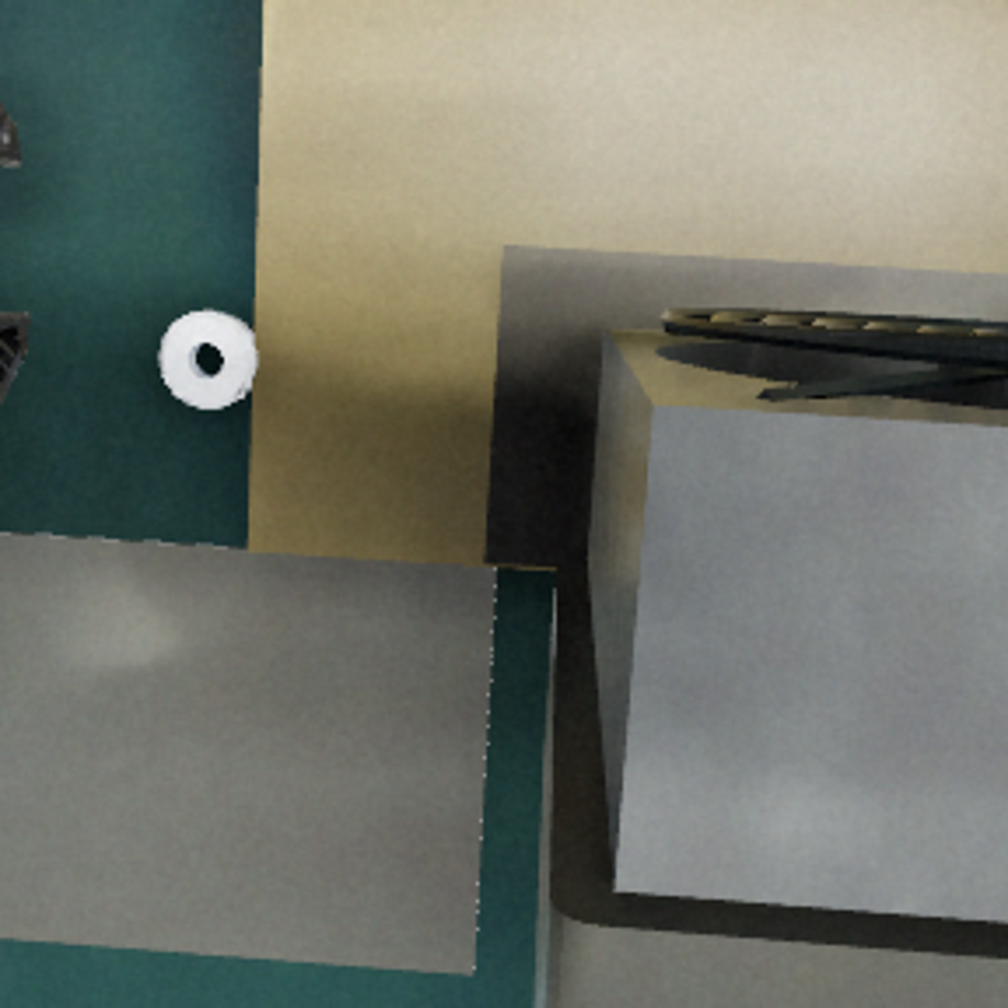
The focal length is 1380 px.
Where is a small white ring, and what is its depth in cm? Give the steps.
Location: (236, 372)
Endpoints: (161, 360), (258, 360)
Size in pixels = 258 - 161 = 97 px
Physical size ≈ 1.6 cm
Distance = focal length · physical size / size in pixels = 1380 · 1.6 / 97 = 22.8 cm
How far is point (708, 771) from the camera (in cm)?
10.5
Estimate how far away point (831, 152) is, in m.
0.216
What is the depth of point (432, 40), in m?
0.216
